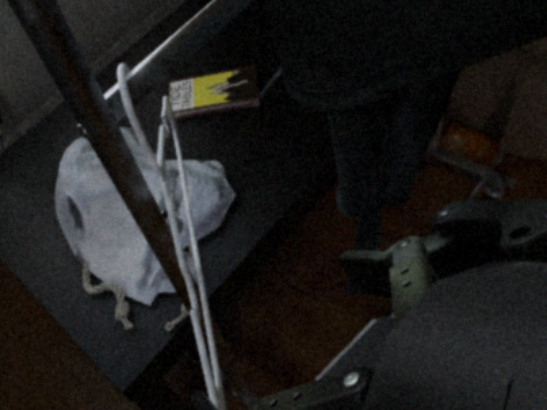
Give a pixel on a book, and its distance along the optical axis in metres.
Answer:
(194, 96), 0.902 metres

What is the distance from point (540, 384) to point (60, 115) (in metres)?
1.010

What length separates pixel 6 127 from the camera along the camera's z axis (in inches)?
51.67

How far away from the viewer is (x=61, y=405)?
3.471 ft

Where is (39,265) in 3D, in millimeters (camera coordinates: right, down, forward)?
(-382, 101, 742)

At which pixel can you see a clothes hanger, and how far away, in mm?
(195, 315), 396 mm

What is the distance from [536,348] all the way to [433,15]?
0.156 metres

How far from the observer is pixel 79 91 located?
29.7 centimetres

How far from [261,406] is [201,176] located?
65.6cm

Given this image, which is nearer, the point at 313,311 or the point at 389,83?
the point at 389,83

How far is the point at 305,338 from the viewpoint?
1.115 meters

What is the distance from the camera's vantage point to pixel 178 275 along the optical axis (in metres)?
0.512

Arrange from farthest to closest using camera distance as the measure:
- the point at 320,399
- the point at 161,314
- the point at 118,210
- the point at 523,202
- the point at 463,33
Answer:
the point at 118,210, the point at 161,314, the point at 463,33, the point at 523,202, the point at 320,399

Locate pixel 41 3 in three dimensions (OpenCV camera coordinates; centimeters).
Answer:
(-12.9, -11.2, 24.7)

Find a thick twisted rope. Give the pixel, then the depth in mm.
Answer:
[123, 313], 666 mm

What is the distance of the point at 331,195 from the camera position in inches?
52.09

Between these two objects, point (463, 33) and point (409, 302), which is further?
point (463, 33)

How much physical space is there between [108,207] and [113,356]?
0.222 meters

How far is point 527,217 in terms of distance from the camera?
0.164 meters

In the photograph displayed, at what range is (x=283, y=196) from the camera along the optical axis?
0.779m
